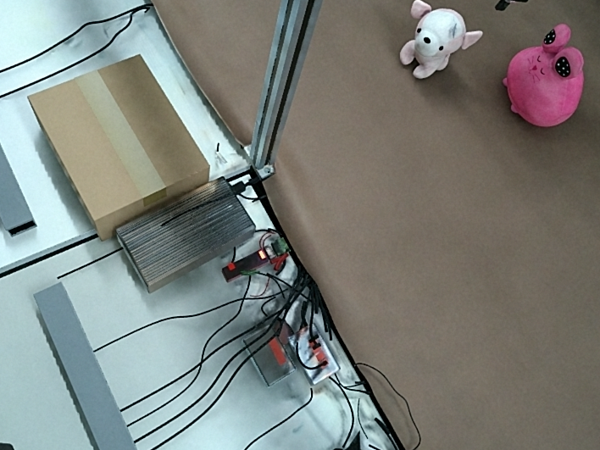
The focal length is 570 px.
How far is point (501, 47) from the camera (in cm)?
144.6
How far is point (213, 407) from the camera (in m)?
1.002
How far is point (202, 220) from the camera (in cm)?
107.9
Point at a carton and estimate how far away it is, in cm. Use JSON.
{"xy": [133, 130], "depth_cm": 107.6}
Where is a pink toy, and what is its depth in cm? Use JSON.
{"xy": [542, 82], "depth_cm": 126.5}
